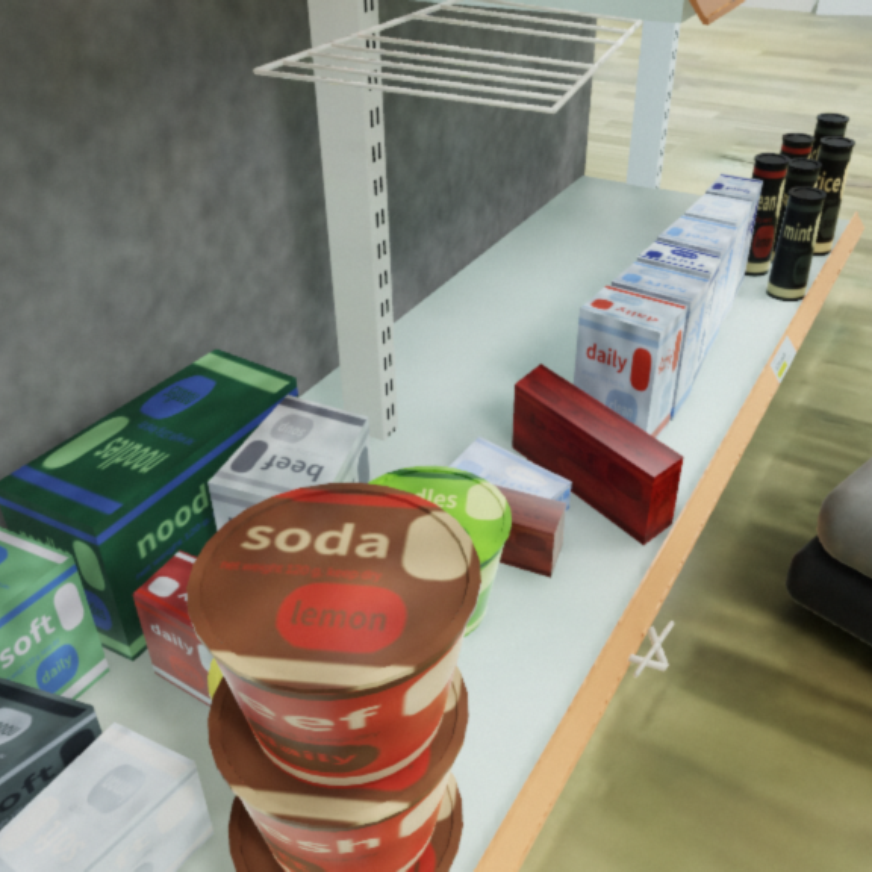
Range to the dark red box at (x=582, y=450)? About 94.3 cm from the camera.
Which has the larger distance to the camera, the dark bottle at (x=783, y=279) or the red noodle bowl at (x=377, y=582)? The dark bottle is further away.
is the red noodle bowl at (x=377, y=582) thinner than 28 cm across yes
